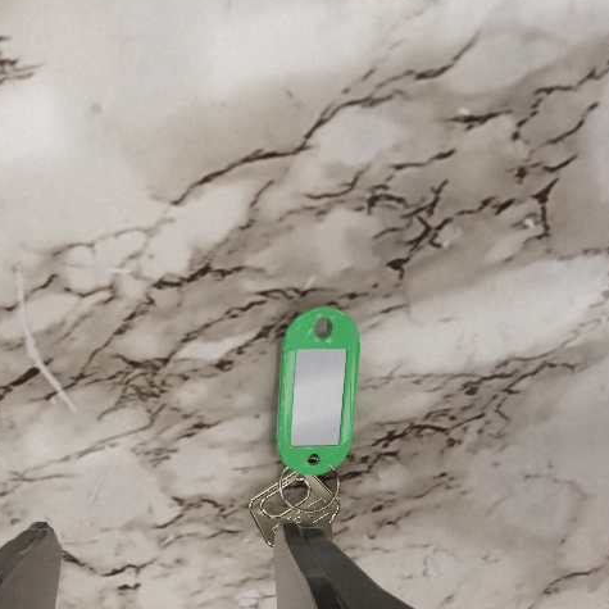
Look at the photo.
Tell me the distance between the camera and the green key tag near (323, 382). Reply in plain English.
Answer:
I'd estimate 219 mm.
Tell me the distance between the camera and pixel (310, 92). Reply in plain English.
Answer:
I'd estimate 207 mm.
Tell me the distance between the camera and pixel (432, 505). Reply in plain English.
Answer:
I'd estimate 238 mm.
